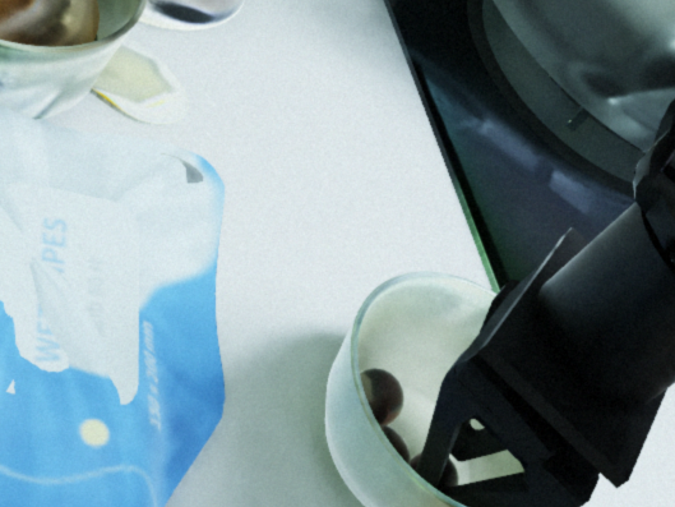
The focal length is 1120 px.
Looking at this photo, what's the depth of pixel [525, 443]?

0.394m

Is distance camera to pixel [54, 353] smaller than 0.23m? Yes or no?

no

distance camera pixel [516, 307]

0.394m

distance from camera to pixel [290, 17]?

0.646m

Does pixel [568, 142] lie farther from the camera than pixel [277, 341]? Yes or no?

yes

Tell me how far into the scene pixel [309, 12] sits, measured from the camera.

0.658m

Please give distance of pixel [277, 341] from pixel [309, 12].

0.238m

